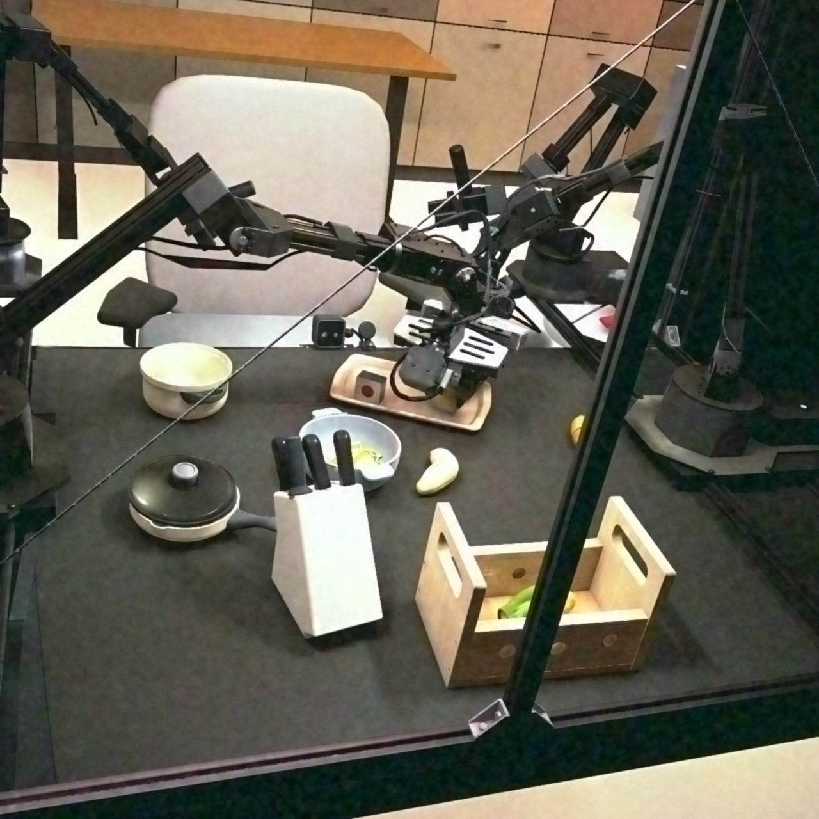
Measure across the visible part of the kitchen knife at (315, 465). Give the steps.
Physical span ≈ 5.4 cm
Endpoints: (308, 434), (322, 489)
Apparent span = √((322 − 308)² + (489 − 434)²) = 57 px
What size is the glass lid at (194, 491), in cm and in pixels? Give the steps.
Physical span ≈ 11.6 cm
Endpoints: (127, 491), (237, 491)
Apparent span = 237 − 127 = 110 px
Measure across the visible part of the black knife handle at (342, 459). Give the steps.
Physical span ≈ 5.4 cm
Endpoints: (342, 429), (342, 486)
Apparent span = 486 − 429 = 57 px
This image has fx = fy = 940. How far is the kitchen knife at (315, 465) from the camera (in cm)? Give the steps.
Distance = focal length × physical span / apparent span = 940 × 5.4 / 57 = 89.1 cm
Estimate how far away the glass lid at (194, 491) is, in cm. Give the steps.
Distance = focal length × physical span / apparent span = 940 × 11.6 / 110 = 99.1 cm
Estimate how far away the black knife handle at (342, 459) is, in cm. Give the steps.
Distance = focal length × physical span / apparent span = 940 × 5.4 / 57 = 89.1 cm
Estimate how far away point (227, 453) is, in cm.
116.1
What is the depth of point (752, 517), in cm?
118.1
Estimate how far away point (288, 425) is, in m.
1.236
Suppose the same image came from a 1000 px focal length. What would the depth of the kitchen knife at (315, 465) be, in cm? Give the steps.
Distance = focal length × physical span / apparent span = 1000 × 5.4 / 57 = 94.7 cm
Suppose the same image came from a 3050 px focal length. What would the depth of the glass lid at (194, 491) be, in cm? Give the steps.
Distance = focal length × physical span / apparent span = 3050 × 11.6 / 110 = 321.6 cm
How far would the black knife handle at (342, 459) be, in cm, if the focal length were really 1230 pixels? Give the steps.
Distance = focal length × physical span / apparent span = 1230 × 5.4 / 57 = 116.5 cm
